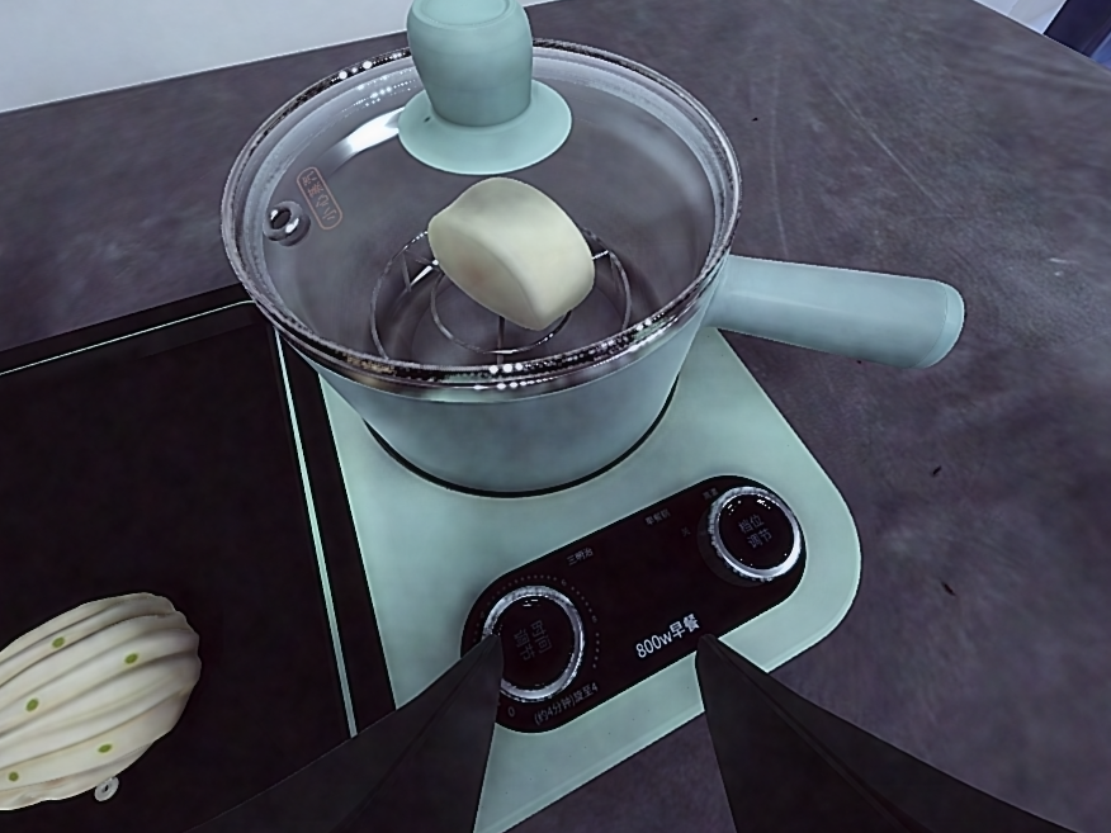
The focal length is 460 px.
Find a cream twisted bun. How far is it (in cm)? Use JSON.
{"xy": [77, 695], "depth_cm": 13.0}
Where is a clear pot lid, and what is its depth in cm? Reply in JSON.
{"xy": [584, 193], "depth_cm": 12.1}
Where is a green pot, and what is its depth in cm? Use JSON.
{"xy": [425, 426], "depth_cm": 13.3}
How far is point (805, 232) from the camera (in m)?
0.34
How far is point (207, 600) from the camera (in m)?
0.17
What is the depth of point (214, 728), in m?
0.15
